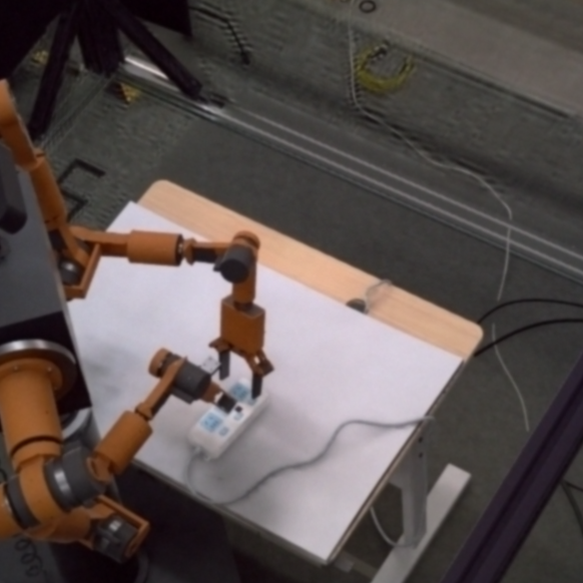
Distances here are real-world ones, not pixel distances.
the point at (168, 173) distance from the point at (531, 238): 3.1ft
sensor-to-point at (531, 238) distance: 14.3ft
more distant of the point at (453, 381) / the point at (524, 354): The point at (524, 354)
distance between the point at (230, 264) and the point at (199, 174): 4.9ft
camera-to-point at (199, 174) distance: 15.0ft
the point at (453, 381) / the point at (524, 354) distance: 2.6ft
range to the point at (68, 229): 10.3ft
